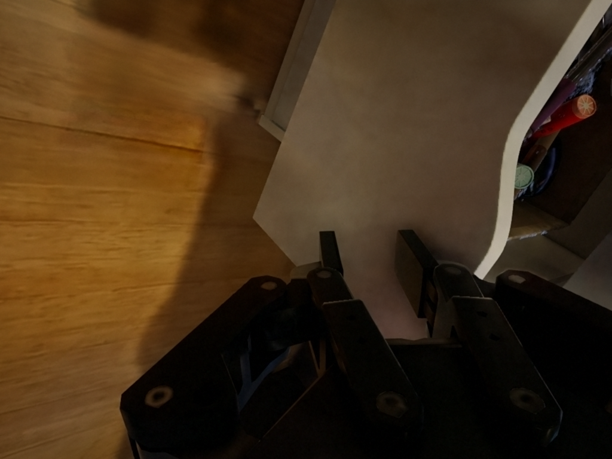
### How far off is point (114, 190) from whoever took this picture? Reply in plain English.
Relative to the camera, point (114, 190) sits at a depth of 21.3 inches.

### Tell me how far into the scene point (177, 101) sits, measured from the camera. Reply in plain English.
In this image, the depth of point (177, 101) is roughly 20.5 inches.

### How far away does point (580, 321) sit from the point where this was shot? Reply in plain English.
Looking through the camera, point (580, 321) is about 3.9 inches away.

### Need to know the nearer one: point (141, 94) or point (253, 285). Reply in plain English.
Depth-wise, of point (141, 94) and point (253, 285), the nearer is point (253, 285).

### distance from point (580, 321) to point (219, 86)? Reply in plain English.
The distance separating point (580, 321) and point (219, 86) is roughly 21.2 inches.

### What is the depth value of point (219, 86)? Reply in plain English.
Judging by eye, point (219, 86) is 21.4 inches from the camera.

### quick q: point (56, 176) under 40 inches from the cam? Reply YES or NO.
YES

